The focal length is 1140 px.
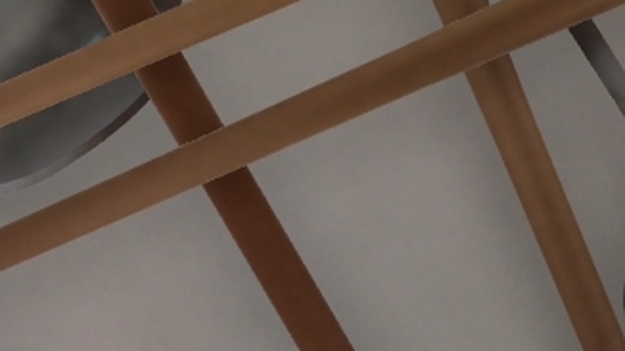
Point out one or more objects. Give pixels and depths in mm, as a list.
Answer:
- brown chopstick (127, 190): 136 mm

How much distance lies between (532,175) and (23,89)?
0.232 ft

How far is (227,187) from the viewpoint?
14.6 cm

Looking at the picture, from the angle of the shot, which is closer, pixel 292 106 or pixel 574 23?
pixel 292 106

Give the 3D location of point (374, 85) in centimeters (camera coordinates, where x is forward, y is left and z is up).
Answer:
(15.2, -0.8, 1.2)

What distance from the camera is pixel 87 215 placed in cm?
13.4

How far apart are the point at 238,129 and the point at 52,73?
25 mm

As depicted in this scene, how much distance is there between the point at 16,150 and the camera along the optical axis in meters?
0.162

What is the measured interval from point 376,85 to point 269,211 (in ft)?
0.075

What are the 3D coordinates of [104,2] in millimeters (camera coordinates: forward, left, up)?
(163, 30, 25)

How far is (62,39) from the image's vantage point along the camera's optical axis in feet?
0.583

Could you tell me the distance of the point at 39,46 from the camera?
0.176m

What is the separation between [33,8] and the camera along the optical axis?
17.8 centimetres

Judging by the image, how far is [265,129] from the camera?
0.474 ft

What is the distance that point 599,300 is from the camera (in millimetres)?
153

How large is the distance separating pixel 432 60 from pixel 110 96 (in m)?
0.048
